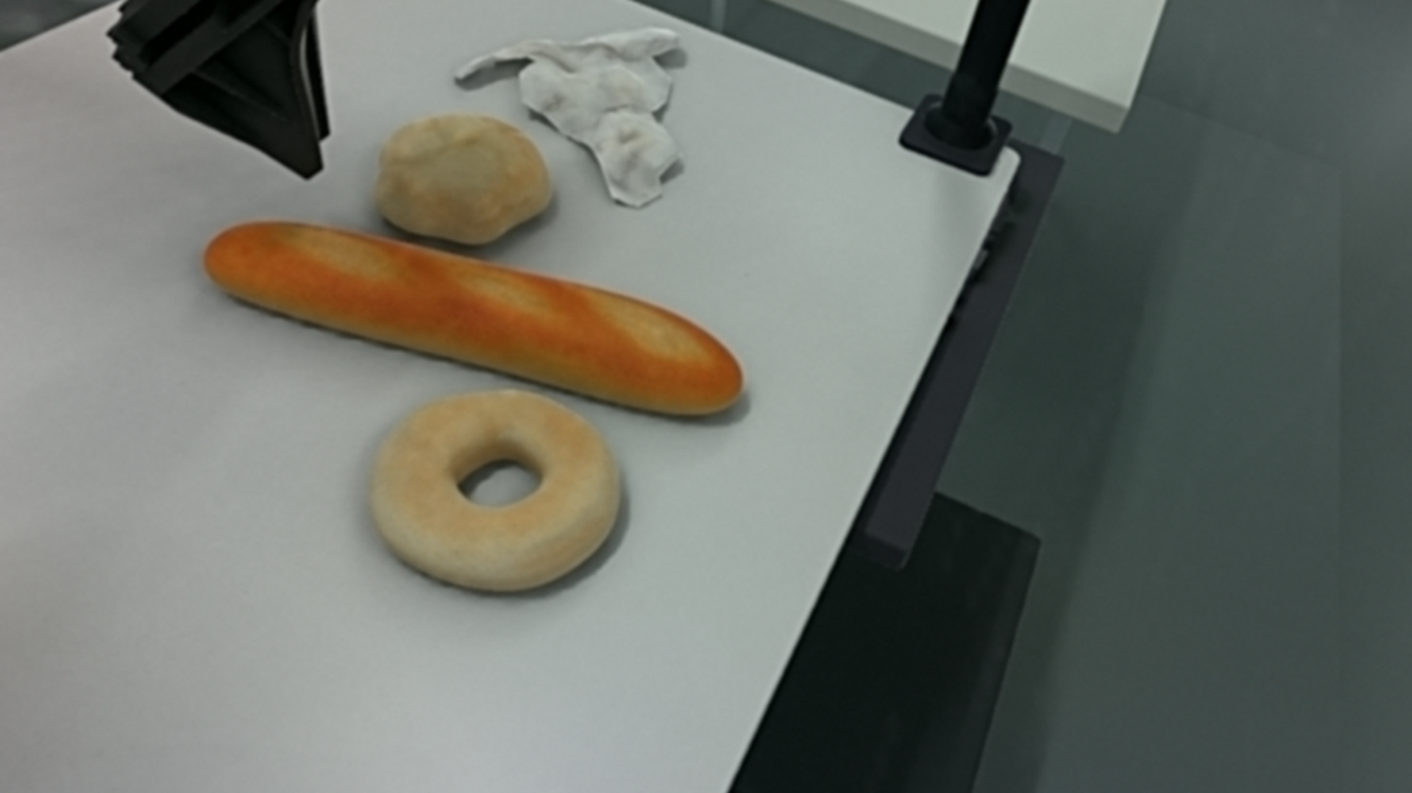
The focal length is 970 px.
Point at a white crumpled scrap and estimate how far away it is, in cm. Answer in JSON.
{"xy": [594, 78], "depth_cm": 67.7}
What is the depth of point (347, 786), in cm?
36.5
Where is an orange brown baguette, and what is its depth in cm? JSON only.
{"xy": [643, 340], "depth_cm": 49.5}
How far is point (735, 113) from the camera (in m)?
0.71
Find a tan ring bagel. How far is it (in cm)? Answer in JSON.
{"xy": [405, 491], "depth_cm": 42.1}
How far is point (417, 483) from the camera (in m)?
0.42
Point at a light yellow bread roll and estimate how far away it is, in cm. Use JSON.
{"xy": [477, 180], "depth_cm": 55.2}
